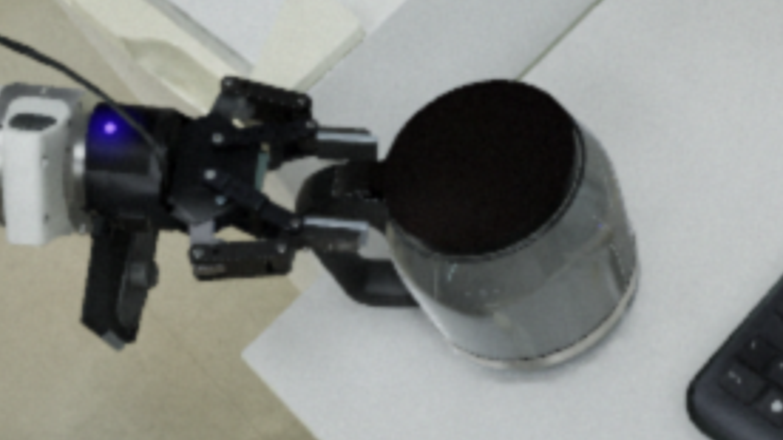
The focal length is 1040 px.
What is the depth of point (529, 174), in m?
0.586
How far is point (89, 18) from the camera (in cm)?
86.3
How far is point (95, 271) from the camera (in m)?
0.671
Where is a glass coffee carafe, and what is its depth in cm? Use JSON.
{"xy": [512, 293], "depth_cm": 60.4}
